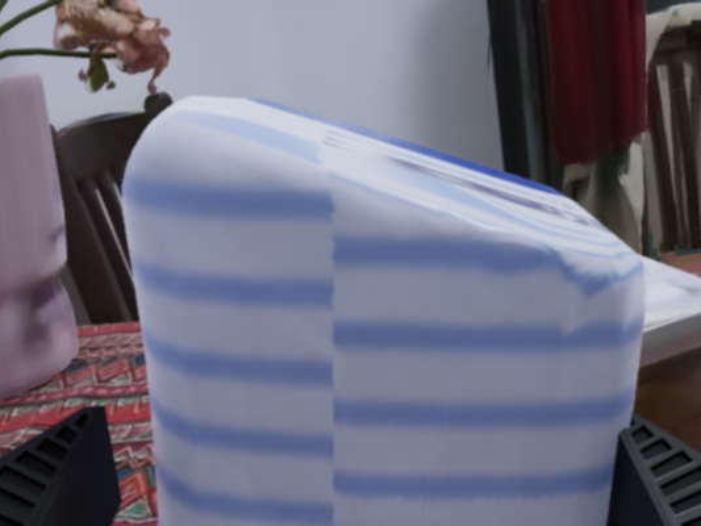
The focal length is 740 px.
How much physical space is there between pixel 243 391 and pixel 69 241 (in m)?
0.842

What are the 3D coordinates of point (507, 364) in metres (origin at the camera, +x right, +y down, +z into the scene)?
(0.030, 0.019, 0.140)

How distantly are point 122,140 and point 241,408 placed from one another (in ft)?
3.288

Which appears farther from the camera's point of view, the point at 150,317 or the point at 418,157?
the point at 418,157

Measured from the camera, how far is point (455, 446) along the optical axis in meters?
0.146

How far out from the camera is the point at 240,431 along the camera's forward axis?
0.151 meters

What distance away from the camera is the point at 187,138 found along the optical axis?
0.139 meters

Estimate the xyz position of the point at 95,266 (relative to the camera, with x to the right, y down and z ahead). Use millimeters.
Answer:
(-327, 4, 960)

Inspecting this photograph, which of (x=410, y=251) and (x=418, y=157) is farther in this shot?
(x=418, y=157)

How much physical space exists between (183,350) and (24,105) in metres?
0.564

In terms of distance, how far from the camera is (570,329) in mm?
139

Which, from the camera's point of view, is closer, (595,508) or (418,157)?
(595,508)

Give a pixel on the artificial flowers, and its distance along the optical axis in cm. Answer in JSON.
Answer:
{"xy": [100, 34], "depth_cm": 74.1}

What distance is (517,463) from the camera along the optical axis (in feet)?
0.485

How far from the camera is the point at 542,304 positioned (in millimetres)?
136

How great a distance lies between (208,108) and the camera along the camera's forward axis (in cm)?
16.7

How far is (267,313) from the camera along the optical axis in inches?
5.50

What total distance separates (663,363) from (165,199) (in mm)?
267
